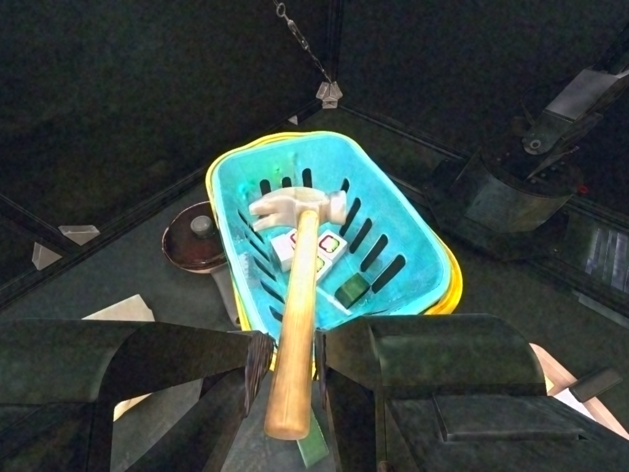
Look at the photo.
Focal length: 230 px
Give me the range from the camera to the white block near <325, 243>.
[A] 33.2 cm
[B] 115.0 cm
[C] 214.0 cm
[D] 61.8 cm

A

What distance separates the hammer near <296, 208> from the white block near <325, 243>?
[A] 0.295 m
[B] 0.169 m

B

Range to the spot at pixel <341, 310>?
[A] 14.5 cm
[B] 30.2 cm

B

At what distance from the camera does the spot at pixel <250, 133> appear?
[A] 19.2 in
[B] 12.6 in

A

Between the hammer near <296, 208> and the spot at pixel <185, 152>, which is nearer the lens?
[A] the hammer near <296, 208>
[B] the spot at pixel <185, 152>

A

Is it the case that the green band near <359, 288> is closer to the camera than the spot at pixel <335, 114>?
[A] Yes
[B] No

A

